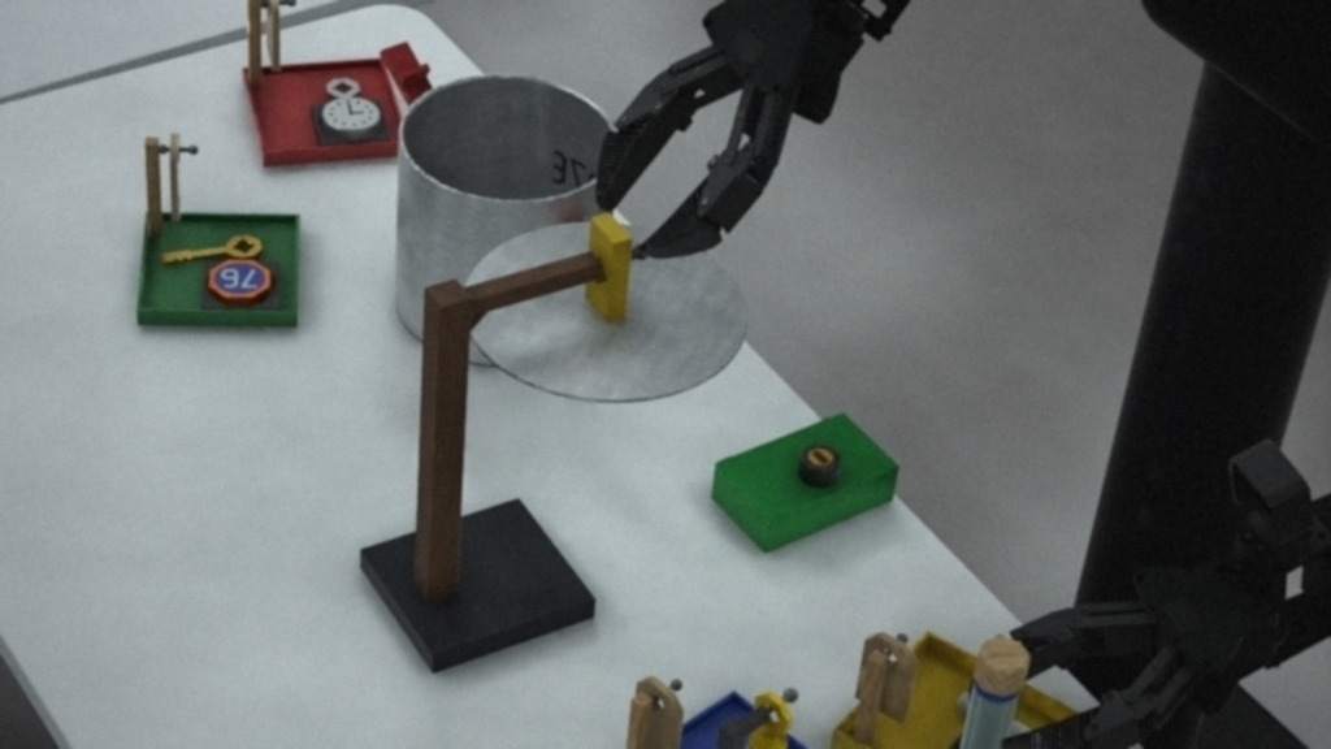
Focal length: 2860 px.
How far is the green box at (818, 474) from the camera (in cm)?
200.9
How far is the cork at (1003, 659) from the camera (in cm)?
175.6
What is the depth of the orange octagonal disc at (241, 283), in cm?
206.3
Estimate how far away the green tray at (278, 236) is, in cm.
214.5
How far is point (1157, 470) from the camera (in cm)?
224.6
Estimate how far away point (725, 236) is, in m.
3.468
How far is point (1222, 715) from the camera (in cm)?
281.8
